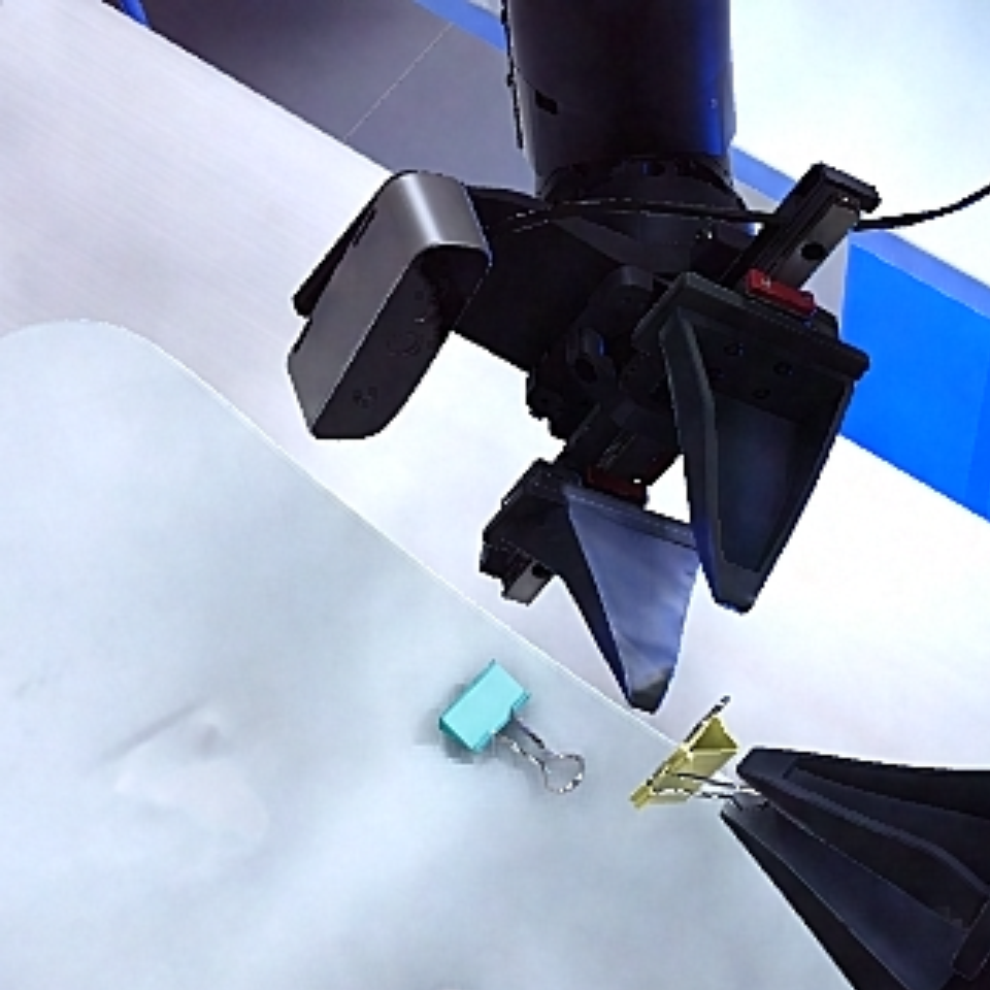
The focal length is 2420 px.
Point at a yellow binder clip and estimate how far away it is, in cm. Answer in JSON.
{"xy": [688, 768], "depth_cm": 57.0}
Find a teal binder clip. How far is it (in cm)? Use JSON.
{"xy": [484, 719], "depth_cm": 75.4}
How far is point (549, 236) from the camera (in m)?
0.634
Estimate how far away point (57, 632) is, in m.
0.767
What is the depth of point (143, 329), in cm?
89.1
